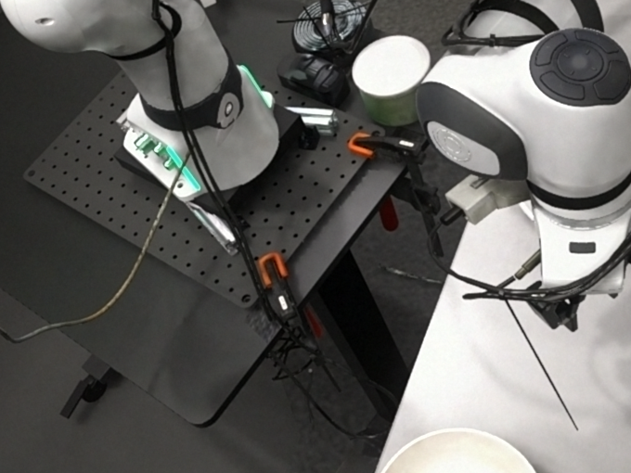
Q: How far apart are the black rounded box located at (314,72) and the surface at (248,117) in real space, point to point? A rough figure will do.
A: approx 18 cm
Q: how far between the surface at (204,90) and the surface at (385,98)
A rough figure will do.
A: Straight line: 25 cm.
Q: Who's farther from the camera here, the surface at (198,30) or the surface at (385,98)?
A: Farther: the surface at (385,98)
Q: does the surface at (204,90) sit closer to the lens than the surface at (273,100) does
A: Yes.
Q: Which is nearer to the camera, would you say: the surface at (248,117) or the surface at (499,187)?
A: I'd say the surface at (499,187).
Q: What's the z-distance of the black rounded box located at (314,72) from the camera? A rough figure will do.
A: 120 cm from the camera.
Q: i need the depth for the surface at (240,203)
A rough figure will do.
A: Close to 111 cm.
